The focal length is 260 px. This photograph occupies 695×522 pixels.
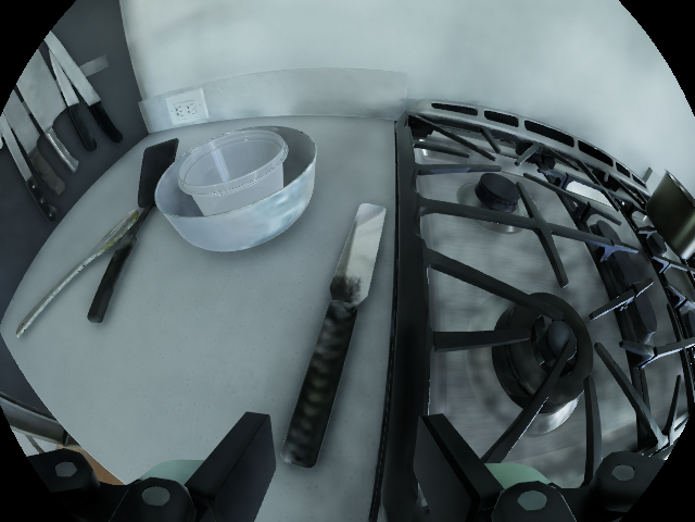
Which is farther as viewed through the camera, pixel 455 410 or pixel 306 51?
pixel 306 51

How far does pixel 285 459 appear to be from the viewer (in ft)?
0.410

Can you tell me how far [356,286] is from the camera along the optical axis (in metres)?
0.214

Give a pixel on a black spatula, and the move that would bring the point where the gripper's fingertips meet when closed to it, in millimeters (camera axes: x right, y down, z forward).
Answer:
[154, 169], offset (-291, -193, 235)

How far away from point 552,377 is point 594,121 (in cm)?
62.5

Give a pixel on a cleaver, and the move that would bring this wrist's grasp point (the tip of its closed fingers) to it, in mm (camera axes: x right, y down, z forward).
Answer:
[73, 163], offset (-580, -260, 232)

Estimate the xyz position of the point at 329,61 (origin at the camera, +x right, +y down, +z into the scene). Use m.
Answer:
(-0.035, -0.384, 0.396)

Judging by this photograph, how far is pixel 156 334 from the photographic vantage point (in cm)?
18.7

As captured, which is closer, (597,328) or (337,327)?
(337,327)

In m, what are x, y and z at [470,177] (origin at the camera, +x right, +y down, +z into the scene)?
(0.208, -0.140, 0.388)

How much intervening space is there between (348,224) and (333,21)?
15.83 inches

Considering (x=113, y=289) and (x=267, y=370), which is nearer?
(x=267, y=370)

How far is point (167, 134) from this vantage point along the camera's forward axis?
49.1 cm

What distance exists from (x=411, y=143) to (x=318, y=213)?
0.487 ft

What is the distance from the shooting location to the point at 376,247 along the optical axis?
245 millimetres

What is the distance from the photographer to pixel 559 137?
35.9 centimetres

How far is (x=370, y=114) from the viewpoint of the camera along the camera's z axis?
1.516 feet

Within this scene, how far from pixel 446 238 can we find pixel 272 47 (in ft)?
1.589

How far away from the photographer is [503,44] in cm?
29.8
